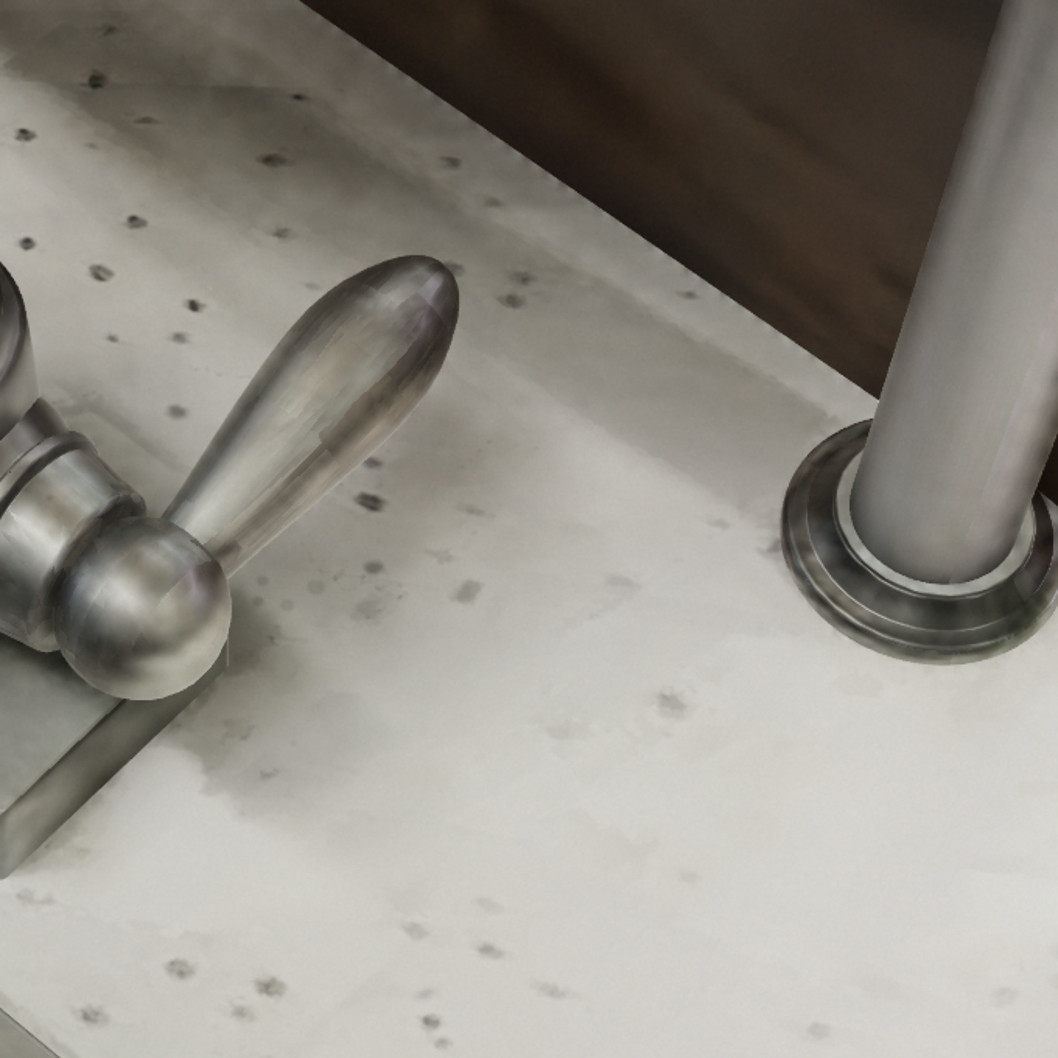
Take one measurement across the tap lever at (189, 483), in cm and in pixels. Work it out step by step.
Actual size ≈ 6.9 cm
Endpoints: (58, 650), (356, 273)
Size in pixels = √((356 − 58)² + (650 − 273)²) = 481 px
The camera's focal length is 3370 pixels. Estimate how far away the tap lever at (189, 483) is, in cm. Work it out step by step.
Distance = focal length × actual size / size in pixels = 3370 × 6.9 / 481 = 48.3 cm
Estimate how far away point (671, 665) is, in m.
0.520
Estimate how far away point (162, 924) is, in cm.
48.8
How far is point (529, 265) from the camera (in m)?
0.560
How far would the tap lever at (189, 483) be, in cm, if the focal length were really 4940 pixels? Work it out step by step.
Distance = focal length × actual size / size in pixels = 4940 × 6.9 / 481 = 70.9 cm
